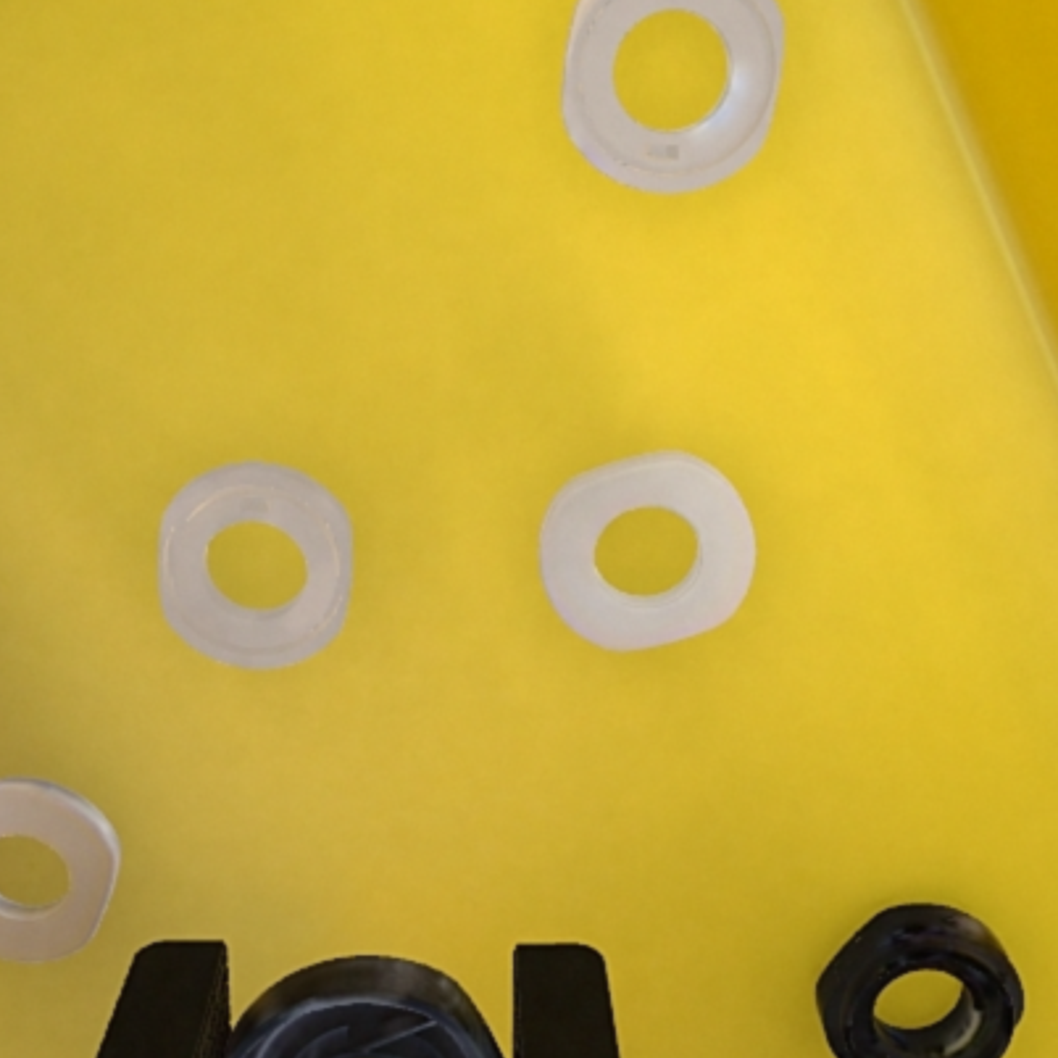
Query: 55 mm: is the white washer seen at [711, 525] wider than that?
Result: no
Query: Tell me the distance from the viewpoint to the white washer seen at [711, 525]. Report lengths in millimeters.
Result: 182
